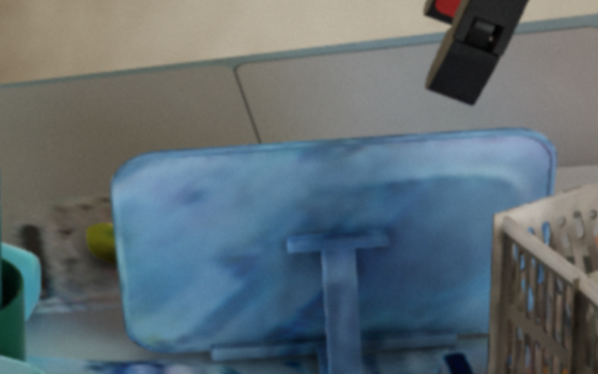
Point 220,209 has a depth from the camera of 1.69 m.
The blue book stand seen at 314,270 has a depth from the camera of 1.75 m.
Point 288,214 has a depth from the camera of 1.70 m.
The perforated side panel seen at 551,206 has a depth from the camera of 1.47 m.
